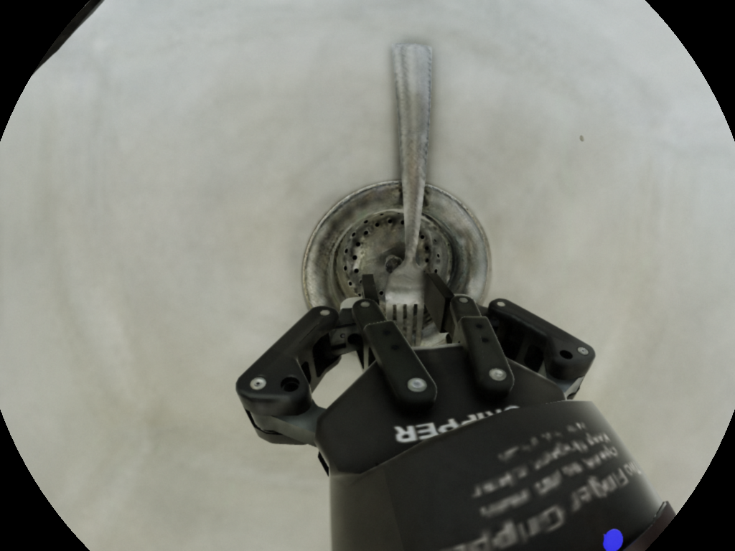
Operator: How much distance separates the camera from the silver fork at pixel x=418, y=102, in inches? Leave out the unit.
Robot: 4.6
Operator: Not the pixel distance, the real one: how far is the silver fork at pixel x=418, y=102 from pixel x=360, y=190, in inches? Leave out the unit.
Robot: 2.2
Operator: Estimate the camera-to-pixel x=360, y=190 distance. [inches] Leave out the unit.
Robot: 5.4
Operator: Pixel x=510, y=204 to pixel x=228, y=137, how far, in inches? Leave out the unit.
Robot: 6.6
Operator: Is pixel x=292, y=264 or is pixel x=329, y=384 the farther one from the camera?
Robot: pixel x=329, y=384
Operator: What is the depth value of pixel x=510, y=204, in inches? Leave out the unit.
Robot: 5.7
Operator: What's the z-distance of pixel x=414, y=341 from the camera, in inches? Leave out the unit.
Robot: 7.0
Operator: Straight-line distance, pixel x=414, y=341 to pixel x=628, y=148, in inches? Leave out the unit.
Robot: 9.4
